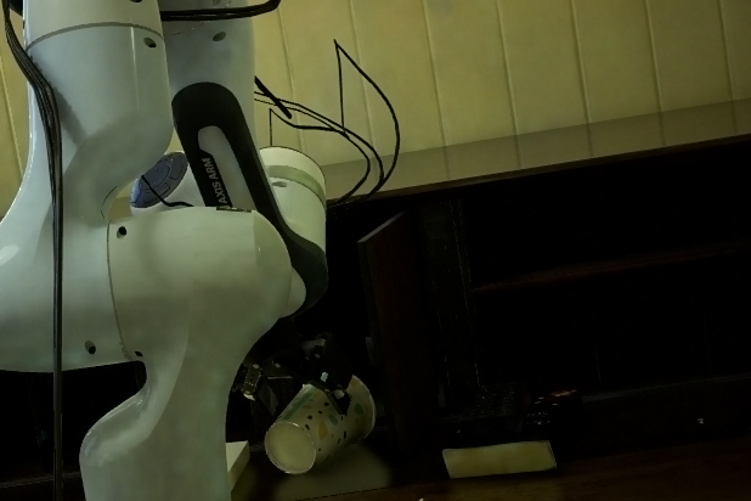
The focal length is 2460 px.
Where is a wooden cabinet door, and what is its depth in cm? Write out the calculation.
Pixel: (399, 303)
Edges: (380, 226), (414, 439)
Apparent size = √((414 - 380)² + (439 - 226)²) = 216 px
Actual size ≈ 22.7 cm
Depth = focal length · actual size / apparent size = 2460 · 22.7 / 216 = 258.5 cm
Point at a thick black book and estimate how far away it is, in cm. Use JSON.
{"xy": [549, 440], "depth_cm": 237.0}
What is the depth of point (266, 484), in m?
2.50
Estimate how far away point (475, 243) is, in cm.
284.9
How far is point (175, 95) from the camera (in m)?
2.16
